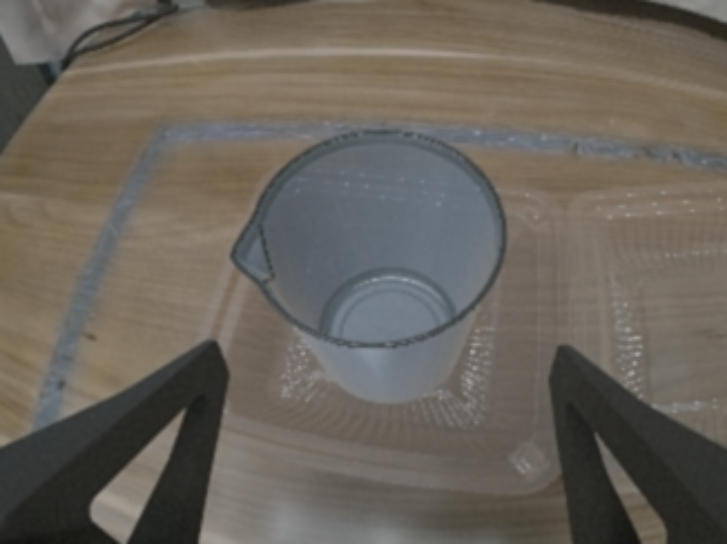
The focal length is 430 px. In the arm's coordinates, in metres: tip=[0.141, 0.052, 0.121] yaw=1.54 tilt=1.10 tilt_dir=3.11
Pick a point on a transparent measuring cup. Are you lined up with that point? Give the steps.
Transparent measuring cup: at (424, 201)
Going straight down, the gripper lands at: (395, 414)
Offset right in the image ≈ 0.012 m
Offset up in the image ≈ 0.067 m
Image right, in the arm's axes = (cos(yaw), sin(yaw)) = (cos(1.54), sin(1.54)) = (0.031, 1.000)
Image up, in the arm's axes = (-sin(yaw), cos(yaw)) = (-1.000, 0.031)
Move = offset right × image right + offset up × image up = 0.012 × (0.031, 1.000) + 0.067 × (-1.000, 0.031) = (-0.067, 0.014) m
New position = tip + move = (0.141, 0.052) + (-0.067, 0.014) = (0.074, 0.066) m
Distance to move = √((-0.067)² + 0.014²) = 0.068 m
Lined up (within 0.02 m)? 0.068 ≥ 0.02, so no
